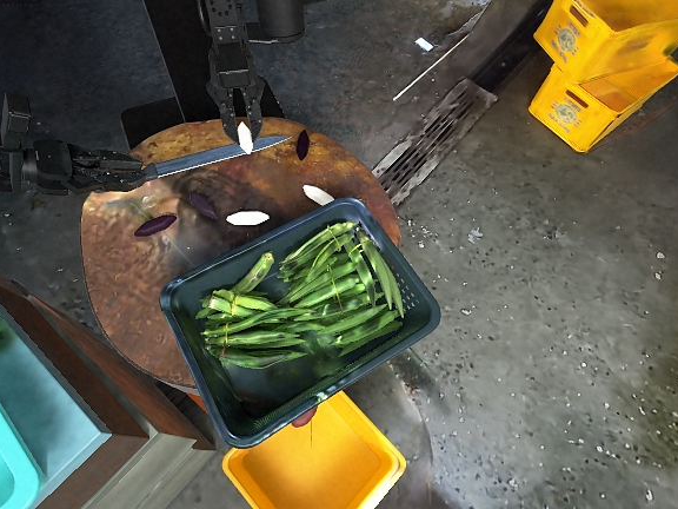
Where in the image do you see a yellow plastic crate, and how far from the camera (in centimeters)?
[577,117], 187.5 centimeters

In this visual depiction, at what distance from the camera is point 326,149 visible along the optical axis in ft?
2.799

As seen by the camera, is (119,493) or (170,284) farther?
(119,493)

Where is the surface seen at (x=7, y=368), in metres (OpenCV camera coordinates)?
(-0.451, 0.154, 0.566)

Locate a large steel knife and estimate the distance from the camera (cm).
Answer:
(193, 162), 80.5 cm

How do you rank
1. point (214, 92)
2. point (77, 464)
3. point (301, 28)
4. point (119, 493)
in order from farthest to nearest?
point (119, 493)
point (214, 92)
point (301, 28)
point (77, 464)

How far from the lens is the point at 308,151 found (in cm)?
84.7

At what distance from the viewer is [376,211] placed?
2.619 feet

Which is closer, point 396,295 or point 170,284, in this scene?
point 170,284

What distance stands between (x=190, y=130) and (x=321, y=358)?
1.735ft

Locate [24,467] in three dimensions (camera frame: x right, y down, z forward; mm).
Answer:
(-338, 227, 446)

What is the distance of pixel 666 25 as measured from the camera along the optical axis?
1.634 meters

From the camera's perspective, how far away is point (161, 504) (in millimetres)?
1154

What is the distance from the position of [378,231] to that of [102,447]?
505mm

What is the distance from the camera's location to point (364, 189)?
2.685 ft

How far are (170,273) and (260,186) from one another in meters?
0.231

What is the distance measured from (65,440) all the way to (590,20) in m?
2.068

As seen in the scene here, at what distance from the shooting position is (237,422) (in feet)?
1.874

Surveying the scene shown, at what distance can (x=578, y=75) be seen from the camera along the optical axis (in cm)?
175.8
